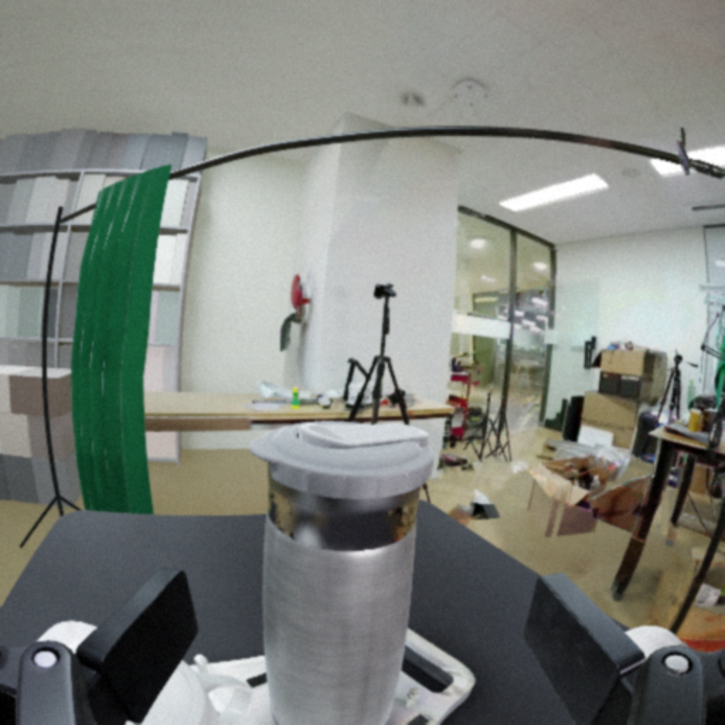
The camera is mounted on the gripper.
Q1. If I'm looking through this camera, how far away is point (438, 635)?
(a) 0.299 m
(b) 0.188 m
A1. a

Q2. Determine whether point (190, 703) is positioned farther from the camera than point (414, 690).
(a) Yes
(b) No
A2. b

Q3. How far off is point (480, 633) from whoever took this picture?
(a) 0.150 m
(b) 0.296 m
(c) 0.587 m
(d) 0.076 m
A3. b

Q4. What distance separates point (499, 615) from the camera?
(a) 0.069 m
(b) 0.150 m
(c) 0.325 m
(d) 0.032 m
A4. c

